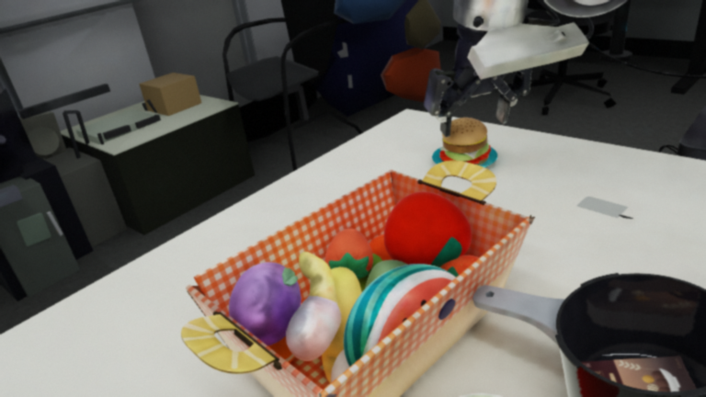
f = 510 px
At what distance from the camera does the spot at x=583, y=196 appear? 66.4 cm.
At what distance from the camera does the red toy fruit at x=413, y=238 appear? 46.6 cm.
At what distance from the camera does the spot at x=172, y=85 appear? 237.0 cm.
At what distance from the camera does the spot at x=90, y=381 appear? 48.0 cm.
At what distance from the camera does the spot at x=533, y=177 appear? 72.1 cm.
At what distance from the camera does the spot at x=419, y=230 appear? 46.5 cm.
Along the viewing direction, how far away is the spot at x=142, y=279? 61.5 cm.
